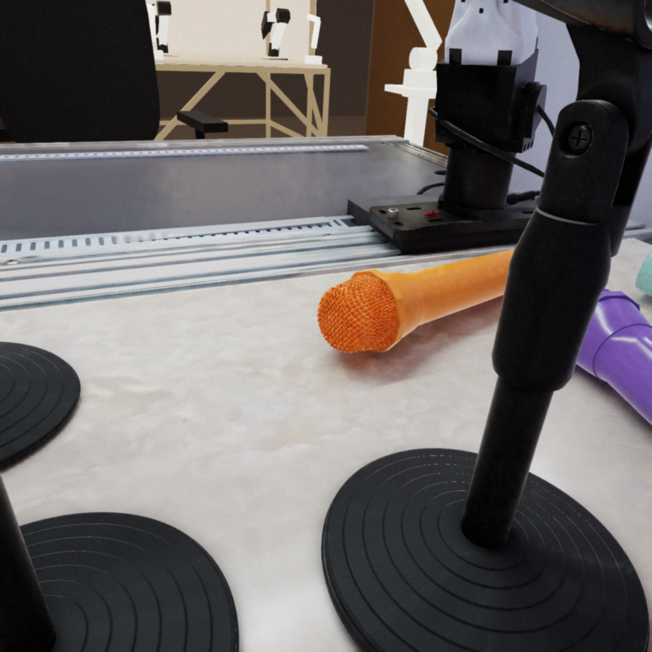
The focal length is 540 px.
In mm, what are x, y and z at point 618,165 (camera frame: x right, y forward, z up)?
(68, 125, 38)

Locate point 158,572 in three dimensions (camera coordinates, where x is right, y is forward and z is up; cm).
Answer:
(-5.7, 18.2, -8.4)

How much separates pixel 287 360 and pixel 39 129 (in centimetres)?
161.5

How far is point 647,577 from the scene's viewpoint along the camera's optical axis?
19.9cm

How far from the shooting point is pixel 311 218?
0.56 meters

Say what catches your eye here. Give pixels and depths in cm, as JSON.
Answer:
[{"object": "orange microphone", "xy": [360, 320], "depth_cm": 29.6}]

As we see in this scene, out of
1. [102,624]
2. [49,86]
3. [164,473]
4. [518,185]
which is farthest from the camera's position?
[49,86]

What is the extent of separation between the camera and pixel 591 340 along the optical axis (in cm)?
29.5

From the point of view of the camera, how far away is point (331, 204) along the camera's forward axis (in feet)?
2.04

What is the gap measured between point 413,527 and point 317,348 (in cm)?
15.5

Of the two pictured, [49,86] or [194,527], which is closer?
[194,527]

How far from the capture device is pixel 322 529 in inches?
8.34

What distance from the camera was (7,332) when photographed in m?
0.33

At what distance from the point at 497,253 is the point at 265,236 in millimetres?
214

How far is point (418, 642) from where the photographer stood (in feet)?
0.53

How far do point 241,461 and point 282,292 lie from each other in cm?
18.3

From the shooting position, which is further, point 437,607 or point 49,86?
point 49,86

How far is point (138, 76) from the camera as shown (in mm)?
1666
